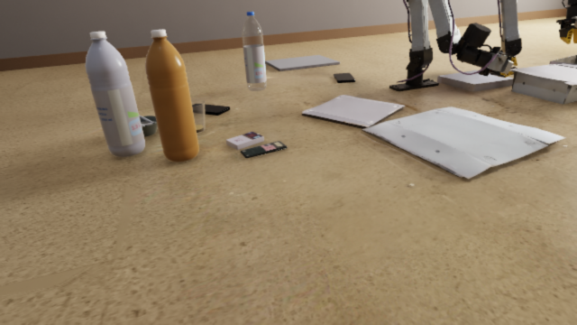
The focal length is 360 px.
The estimated distance from the flattened white box at (480,153) to the orange-brown bottle at (164,73) is 75cm.
The span of the orange-brown bottle at (164,73) from edge to edge is 9cm.
The whitish bottle at (113,97) and the grey board at (274,63) sit about 130cm from each other.
Physically, the whitish bottle at (113,97) is about 31cm in length.
The orange-brown bottle at (164,73) is at a depth of 82cm.
In the real world, the longest dimension of the orange-brown bottle at (164,73) is about 31cm.
